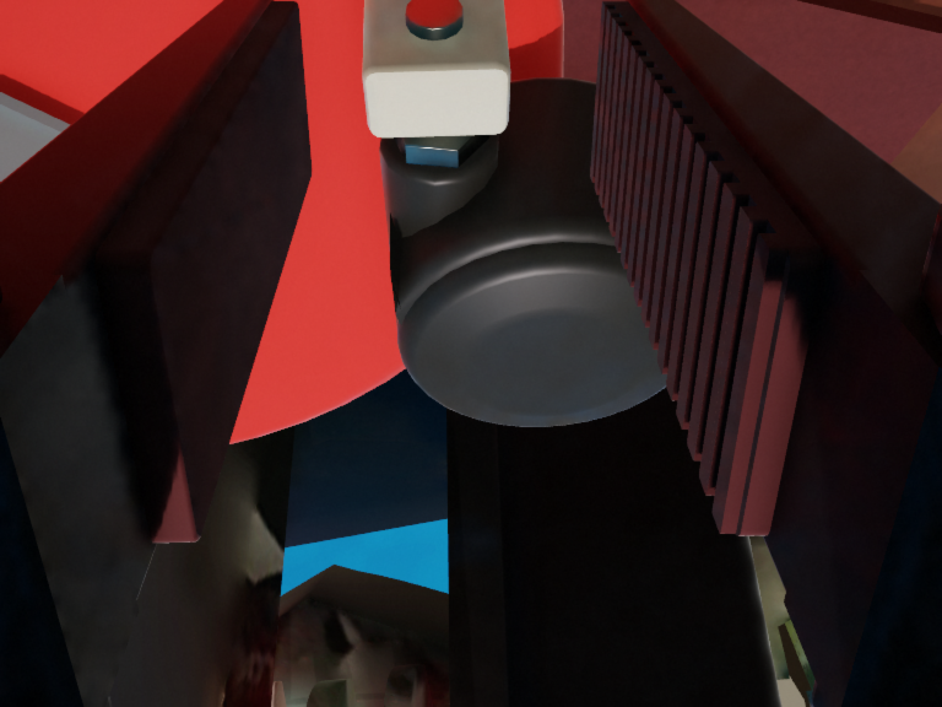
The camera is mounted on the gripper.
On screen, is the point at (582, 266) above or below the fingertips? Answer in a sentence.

In the picture, the point at (582, 266) is below the fingertips.

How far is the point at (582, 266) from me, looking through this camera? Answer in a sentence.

The camera is 142 mm from the point at (582, 266).

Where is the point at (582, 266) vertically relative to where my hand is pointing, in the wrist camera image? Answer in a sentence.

Shift 28 mm down to line up.

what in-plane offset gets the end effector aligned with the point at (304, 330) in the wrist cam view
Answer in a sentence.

Translate 33 mm left and 76 mm down.

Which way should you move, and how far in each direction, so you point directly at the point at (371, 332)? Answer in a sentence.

Jog 18 mm left and 77 mm down.

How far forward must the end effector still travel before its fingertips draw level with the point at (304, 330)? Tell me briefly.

Approximately 78 mm.

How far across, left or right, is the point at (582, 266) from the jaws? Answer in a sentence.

My estimate is 18 mm right.

